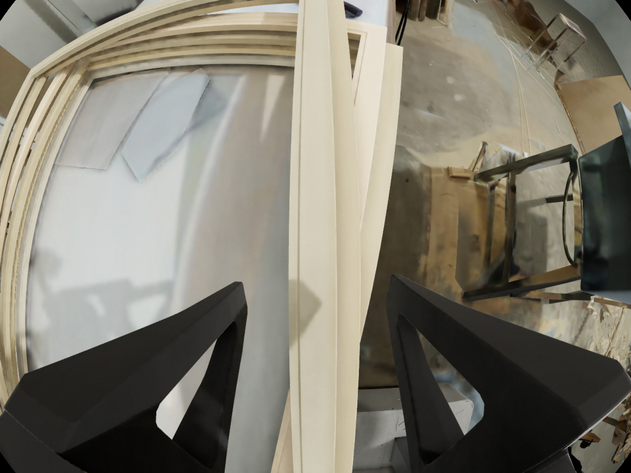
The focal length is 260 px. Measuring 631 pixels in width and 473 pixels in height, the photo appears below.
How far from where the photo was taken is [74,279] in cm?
20.1

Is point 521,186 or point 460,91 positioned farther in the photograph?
point 460,91

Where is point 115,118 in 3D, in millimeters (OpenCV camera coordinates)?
(-239, -140, 228)

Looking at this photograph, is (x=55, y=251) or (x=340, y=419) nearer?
(x=340, y=419)

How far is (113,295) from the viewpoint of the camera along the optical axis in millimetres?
199

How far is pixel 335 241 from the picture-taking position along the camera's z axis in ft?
0.39

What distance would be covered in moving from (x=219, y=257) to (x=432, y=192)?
108.6 centimetres

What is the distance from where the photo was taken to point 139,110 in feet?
0.75

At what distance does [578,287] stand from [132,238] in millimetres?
1984

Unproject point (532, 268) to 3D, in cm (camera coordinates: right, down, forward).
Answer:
(112.2, 16.7, 103.4)

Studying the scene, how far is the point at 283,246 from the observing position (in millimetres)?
207

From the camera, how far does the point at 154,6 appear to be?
0.509 ft

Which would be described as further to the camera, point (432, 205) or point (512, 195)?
point (432, 205)

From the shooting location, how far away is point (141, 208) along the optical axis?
0.21 metres

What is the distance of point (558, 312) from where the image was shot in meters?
1.00

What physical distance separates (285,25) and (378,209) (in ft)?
0.60

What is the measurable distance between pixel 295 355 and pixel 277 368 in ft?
0.32

